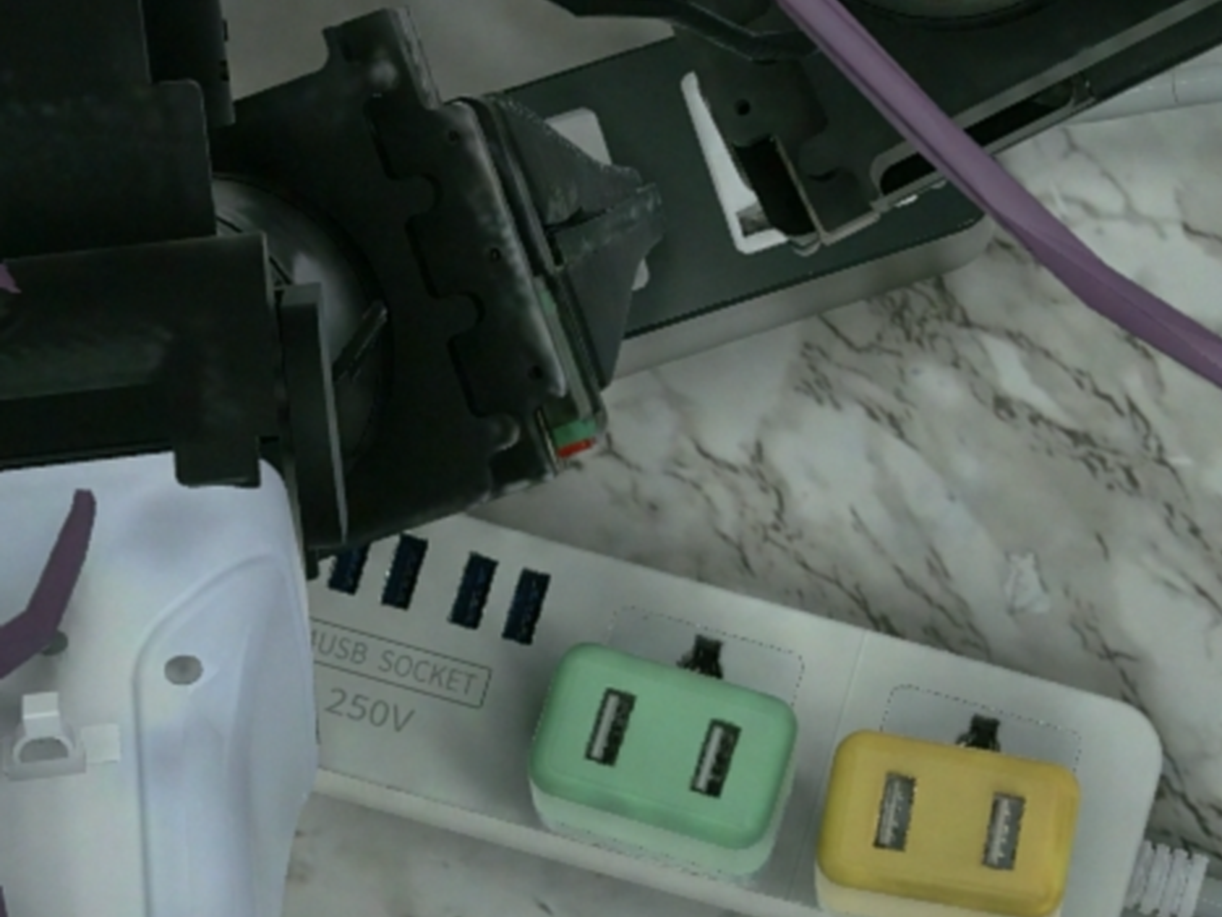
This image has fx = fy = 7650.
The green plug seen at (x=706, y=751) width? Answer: 0.05 metres
